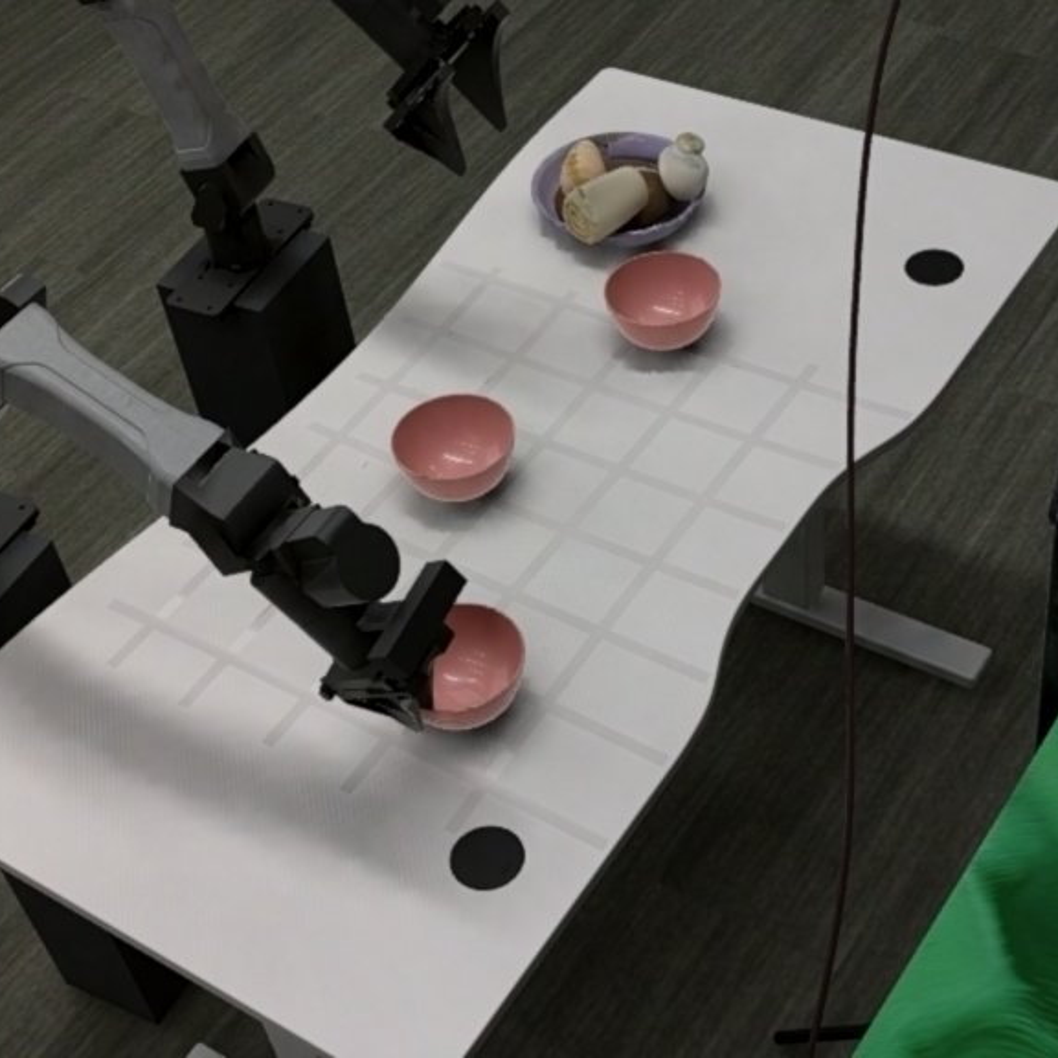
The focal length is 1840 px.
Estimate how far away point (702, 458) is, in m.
1.730
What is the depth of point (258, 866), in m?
1.465
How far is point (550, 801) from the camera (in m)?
1.476
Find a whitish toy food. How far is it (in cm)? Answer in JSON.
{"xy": [684, 160], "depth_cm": 193.6}
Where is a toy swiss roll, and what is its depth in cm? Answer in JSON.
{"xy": [618, 206], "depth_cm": 190.0}
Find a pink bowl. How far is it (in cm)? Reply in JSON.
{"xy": [428, 436], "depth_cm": 175.5}
